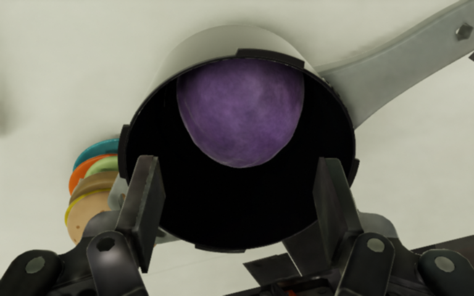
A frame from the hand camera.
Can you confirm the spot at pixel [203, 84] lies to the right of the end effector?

Nope

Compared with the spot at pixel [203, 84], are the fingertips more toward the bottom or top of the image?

The fingertips are nearer the bottom of the image than the spot at pixel [203, 84].

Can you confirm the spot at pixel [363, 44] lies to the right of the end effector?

Yep

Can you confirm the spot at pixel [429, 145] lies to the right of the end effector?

Yep

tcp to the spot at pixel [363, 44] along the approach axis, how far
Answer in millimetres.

Still 98 millimetres.

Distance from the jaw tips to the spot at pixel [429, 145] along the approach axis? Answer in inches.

It's 3.8 inches.

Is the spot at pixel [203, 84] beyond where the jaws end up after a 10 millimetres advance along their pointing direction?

Yep

